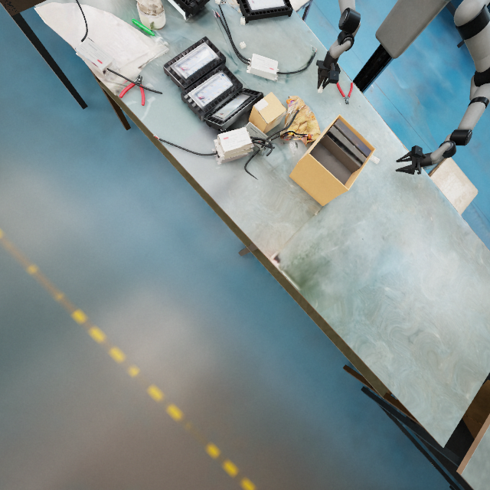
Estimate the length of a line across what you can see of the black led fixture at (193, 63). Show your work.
Physical span ≈ 14.2 cm
Endpoints: (185, 50), (203, 77)
Apparent span = sqrt((203 - 185)^2 + (77 - 50)^2) = 32 px
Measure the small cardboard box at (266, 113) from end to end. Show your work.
Physical span ≈ 14.8 cm
Endpoints: (254, 125), (280, 101)
Apparent span = sqrt((280 - 254)^2 + (125 - 101)^2) = 35 px
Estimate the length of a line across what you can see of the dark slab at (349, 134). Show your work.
Physical span ≈ 19.4 cm
Endpoints: (334, 122), (370, 153)
Apparent span = sqrt((370 - 334)^2 + (153 - 122)^2) = 48 px
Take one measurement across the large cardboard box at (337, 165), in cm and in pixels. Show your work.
Physical span ≈ 22.1 cm
Endpoints: (312, 143), (354, 180)
Apparent span = sqrt((354 - 312)^2 + (180 - 143)^2) = 56 px
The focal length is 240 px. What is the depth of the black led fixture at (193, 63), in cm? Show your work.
Distance from the camera = focal length * physical span / apparent span = 240 * 14.2 / 32 = 106.5 cm
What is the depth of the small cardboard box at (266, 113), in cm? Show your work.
Distance from the camera = focal length * physical span / apparent span = 240 * 14.8 / 35 = 101.5 cm
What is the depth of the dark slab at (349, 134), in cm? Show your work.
Distance from the camera = focal length * physical span / apparent span = 240 * 19.4 / 48 = 97.0 cm
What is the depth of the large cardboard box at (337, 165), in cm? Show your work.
Distance from the camera = focal length * physical span / apparent span = 240 * 22.1 / 56 = 94.7 cm
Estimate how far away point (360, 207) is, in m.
1.172
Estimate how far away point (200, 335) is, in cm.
172.1
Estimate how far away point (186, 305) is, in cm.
172.3
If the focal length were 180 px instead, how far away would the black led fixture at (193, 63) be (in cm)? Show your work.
Distance from the camera = focal length * physical span / apparent span = 180 * 14.2 / 32 = 79.9 cm
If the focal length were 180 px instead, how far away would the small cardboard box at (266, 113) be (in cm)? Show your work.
Distance from the camera = focal length * physical span / apparent span = 180 * 14.8 / 35 = 76.1 cm
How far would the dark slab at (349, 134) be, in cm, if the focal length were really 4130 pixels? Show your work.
Distance from the camera = focal length * physical span / apparent span = 4130 * 19.4 / 48 = 1669.2 cm
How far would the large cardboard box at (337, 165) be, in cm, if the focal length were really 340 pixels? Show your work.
Distance from the camera = focal length * physical span / apparent span = 340 * 22.1 / 56 = 134.2 cm
